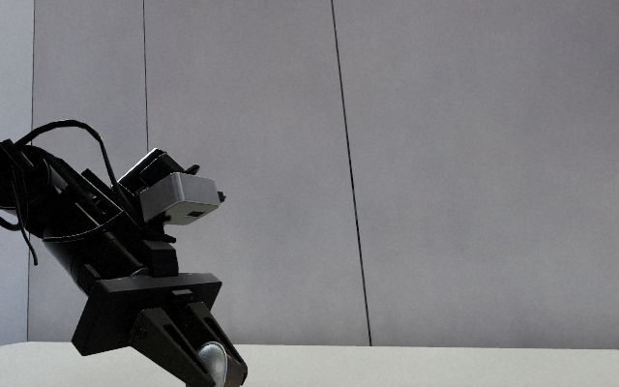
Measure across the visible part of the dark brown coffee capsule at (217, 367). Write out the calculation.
Real size ≈ 1.9 cm
Opposite edges: (208, 372), (233, 359)
Size in the image = √((233 − 208)² + (372 − 359)²) = 28 px
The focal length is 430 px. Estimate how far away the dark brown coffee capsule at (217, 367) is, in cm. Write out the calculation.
Depth = focal length × real size ÷ size in the image = 430 × 1.9 ÷ 28 = 29.2 cm
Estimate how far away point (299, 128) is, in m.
0.622
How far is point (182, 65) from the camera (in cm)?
76.1
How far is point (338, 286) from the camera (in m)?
0.566
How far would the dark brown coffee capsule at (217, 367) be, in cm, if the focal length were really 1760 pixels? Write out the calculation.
Depth = focal length × real size ÷ size in the image = 1760 × 1.9 ÷ 28 = 119.4 cm
